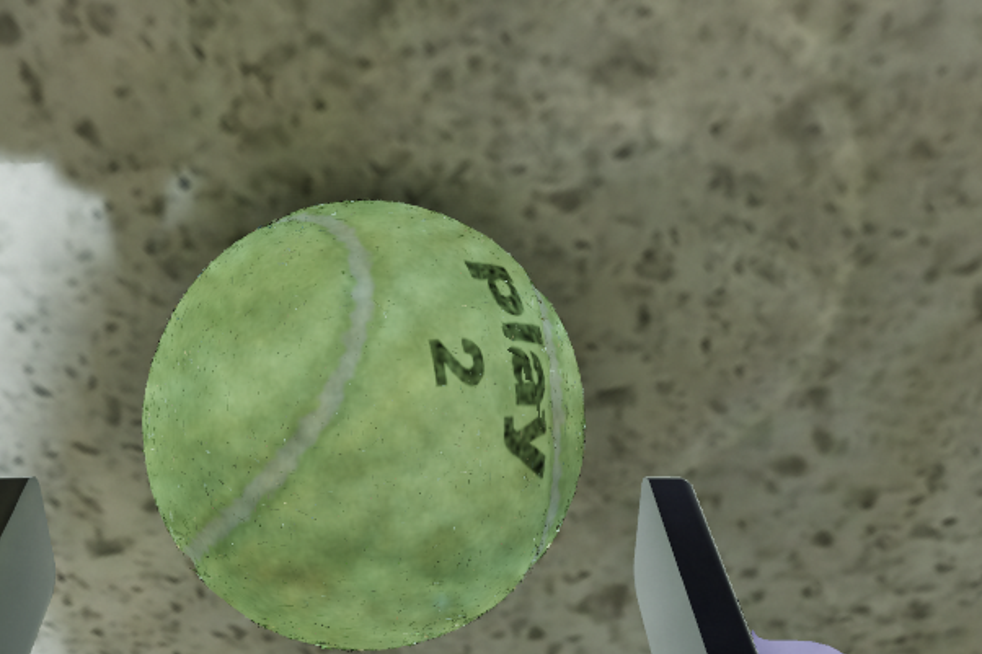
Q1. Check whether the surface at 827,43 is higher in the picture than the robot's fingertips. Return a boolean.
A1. true

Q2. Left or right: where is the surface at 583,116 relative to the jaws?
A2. right

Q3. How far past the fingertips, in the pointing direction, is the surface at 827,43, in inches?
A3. ~1.4 in

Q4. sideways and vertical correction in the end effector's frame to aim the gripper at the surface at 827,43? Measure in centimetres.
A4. right by 7.8 cm, up by 6.0 cm

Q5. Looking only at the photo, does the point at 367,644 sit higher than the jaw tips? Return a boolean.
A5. false

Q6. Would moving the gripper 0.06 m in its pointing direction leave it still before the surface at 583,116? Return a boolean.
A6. false

